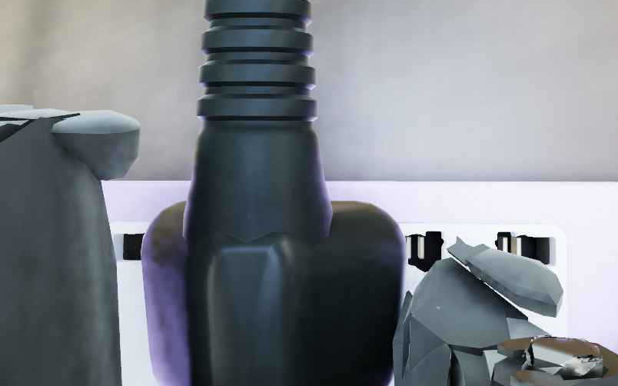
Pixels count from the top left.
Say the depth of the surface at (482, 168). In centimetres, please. Approx. 17.0 centimetres
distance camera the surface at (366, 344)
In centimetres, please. Approx. 9.4 centimetres
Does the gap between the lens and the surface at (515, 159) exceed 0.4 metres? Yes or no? No
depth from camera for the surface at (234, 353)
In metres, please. Approx. 0.084 metres
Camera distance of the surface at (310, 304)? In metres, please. Approx. 0.085 metres
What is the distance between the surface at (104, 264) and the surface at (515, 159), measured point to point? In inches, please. Approx. 4.1 inches
